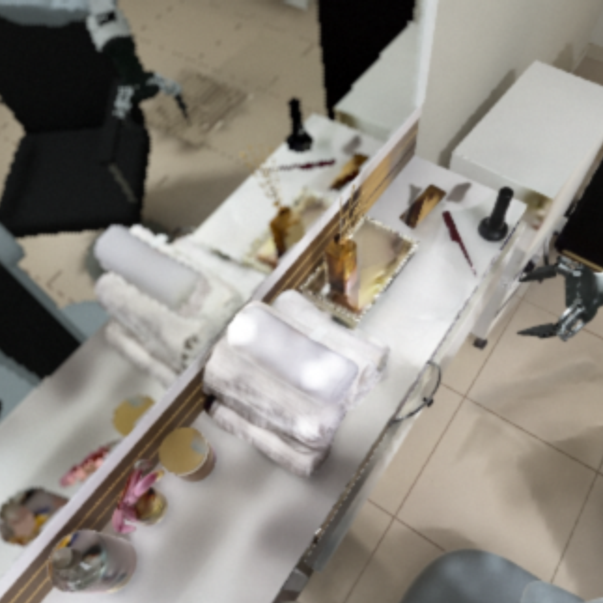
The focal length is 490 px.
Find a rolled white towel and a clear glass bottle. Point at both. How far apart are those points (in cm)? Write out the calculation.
Rolled white towel: at (277, 353), depth ≈ 71.6 cm
Clear glass bottle: at (94, 557), depth ≈ 67.8 cm
Gap across the image ≈ 37.3 cm
Depth gap = 71.6 - 67.8 = 3.8 cm
Distance = √(gap across the image² + depth gap²) = √(37.3² + 3.8²) = 37.5 cm
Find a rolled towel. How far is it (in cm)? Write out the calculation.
Location: (271, 391)
Edge pixels: (207, 354), (334, 431)
Span in pixels = √((334 - 207)² + (431 - 354)²) = 149 px
Actual span ≈ 23.6 cm
Depth = focal length · actual span / span in pixels = 490 · 23.6 / 149 = 77.6 cm
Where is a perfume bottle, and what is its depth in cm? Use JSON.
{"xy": [142, 495], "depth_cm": 75.9}
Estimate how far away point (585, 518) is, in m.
1.672
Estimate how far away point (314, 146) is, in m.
0.796
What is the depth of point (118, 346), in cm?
62.6
